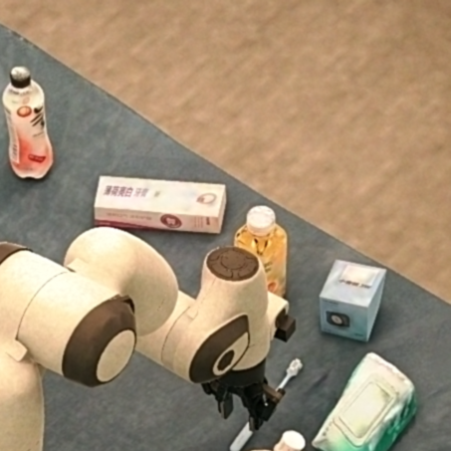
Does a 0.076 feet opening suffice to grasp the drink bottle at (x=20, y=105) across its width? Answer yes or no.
No.

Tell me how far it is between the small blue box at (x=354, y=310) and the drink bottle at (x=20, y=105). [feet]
2.0 feet.

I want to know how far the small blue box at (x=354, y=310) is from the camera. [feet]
11.5 feet.

